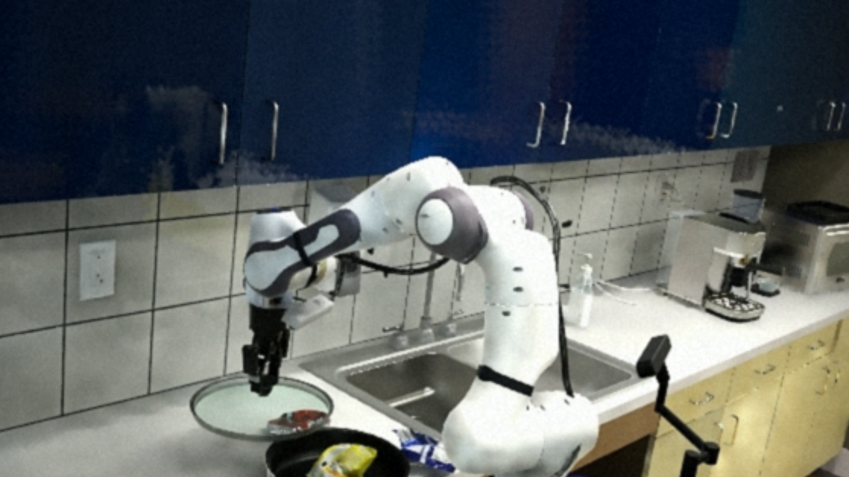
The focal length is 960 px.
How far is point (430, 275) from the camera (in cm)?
260.7
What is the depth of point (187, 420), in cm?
204.7
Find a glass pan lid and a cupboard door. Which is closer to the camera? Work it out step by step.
Glass pan lid: at (286, 410), depth ≈ 180.0 cm
Cupboard door: at (740, 119), depth ≈ 304.7 cm
Depths: 180.0 < 304.7
Answer: glass pan lid
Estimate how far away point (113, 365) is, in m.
2.046
